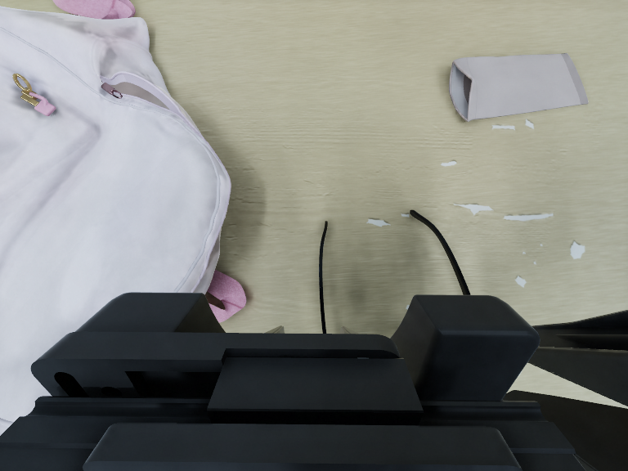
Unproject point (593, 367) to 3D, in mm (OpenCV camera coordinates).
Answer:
(108, 51, 87)

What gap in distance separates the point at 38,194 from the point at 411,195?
0.395m

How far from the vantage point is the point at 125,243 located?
0.181 m

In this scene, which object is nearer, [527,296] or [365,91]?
[527,296]

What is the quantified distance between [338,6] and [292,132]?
213 mm

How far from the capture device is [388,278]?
0.263m

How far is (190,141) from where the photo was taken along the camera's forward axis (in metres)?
0.219

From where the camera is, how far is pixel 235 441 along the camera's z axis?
2.6 centimetres

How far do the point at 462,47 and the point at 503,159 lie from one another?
171 millimetres

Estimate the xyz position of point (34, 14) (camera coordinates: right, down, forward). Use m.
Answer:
(-0.301, -0.239, 0.243)

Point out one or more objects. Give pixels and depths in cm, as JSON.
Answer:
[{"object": "dark glasses", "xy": [429, 224], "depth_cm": 24.8}, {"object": "pale pink pouch", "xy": [530, 78], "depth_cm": 29.4}]

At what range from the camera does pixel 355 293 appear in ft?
0.856

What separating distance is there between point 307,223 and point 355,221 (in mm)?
59

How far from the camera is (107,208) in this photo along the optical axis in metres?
0.196

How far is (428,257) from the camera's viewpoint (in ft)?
0.876

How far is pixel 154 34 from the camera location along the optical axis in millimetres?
323

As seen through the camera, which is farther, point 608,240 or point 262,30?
point 262,30
